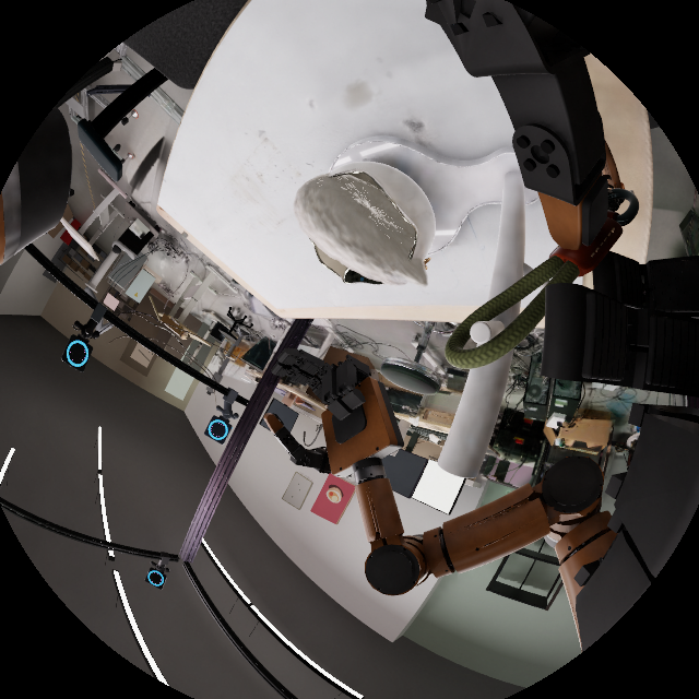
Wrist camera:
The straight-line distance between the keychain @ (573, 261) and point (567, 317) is 2 inches.
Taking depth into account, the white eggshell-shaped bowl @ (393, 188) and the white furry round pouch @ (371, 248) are 2 inches apart.
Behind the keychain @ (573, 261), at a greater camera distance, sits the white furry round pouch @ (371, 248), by 5 inches.
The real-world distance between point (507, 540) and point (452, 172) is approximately 16 inches.
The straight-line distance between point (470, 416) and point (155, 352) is 52 inches.
